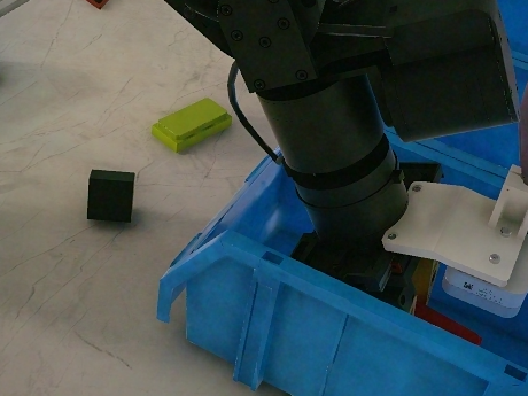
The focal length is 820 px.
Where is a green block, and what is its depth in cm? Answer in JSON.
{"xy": [175, 130], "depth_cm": 67.2}
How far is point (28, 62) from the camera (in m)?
0.746
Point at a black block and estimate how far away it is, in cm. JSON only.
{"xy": [105, 203], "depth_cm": 59.0}
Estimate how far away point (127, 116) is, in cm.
70.3
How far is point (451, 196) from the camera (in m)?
0.456
